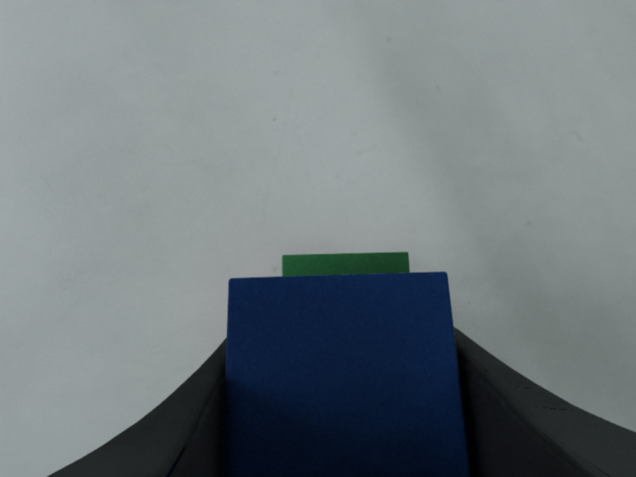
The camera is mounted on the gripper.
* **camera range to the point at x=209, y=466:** 78 mm
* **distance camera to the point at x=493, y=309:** 257 mm
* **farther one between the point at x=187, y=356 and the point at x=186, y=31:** The point at x=186, y=31
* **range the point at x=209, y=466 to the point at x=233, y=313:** 30 mm
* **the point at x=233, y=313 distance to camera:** 94 mm
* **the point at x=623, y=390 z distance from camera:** 245 mm
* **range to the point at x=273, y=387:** 89 mm
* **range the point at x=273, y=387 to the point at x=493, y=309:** 205 mm
